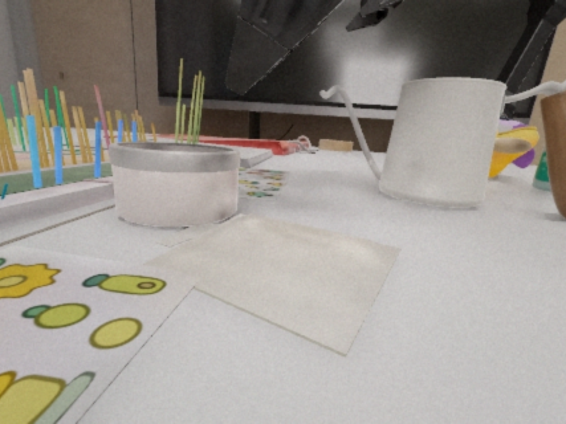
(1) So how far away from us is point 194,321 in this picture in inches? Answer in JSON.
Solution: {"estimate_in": 2.8}
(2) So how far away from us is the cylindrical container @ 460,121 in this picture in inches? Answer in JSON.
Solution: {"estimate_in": 7.8}
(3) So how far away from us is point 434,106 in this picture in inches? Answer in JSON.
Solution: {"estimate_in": 8.0}
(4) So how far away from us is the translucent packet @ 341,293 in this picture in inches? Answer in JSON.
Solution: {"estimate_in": 3.2}
